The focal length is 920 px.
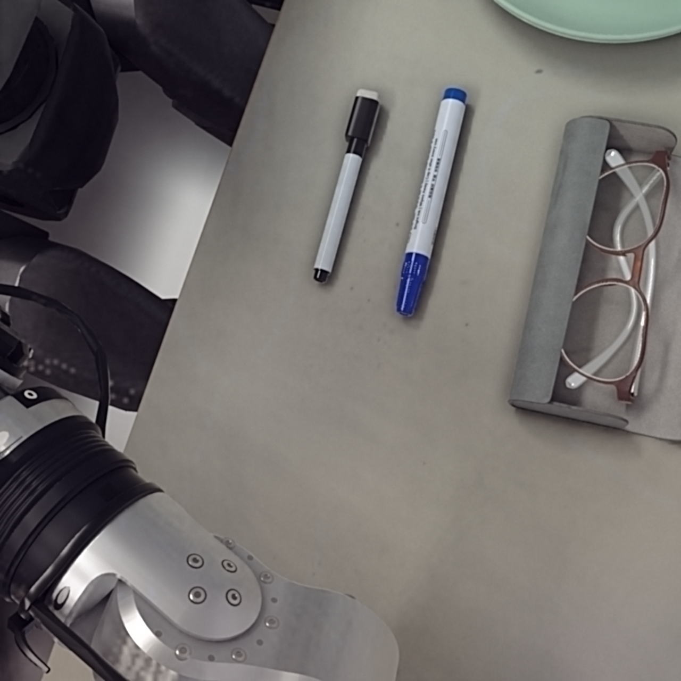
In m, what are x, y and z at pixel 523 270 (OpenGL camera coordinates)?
(0.098, 0.037, -0.490)

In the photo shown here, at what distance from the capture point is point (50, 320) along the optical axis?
24.76 inches

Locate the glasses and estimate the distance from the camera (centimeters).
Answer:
(617,348), 45.7 centimeters

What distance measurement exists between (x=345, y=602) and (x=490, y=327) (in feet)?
0.699

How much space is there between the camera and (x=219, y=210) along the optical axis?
51.0 centimetres

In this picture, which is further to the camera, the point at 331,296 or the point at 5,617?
the point at 5,617

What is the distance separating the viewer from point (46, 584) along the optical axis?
0.289 meters

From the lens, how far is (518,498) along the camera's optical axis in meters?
0.466

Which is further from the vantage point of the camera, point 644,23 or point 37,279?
point 37,279

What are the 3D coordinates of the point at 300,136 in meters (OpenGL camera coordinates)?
(-0.023, 0.115, -0.516)

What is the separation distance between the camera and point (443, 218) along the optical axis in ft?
1.639

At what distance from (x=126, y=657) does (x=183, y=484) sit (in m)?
0.198

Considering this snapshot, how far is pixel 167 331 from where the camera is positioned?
49.9 cm

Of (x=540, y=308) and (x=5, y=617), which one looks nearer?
(x=540, y=308)

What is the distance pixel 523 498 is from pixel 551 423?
0.041 meters

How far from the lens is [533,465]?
469 millimetres

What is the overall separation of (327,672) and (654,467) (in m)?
0.243

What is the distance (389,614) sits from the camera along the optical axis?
459mm

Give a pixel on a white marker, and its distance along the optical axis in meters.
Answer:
[447,136], 0.495 meters
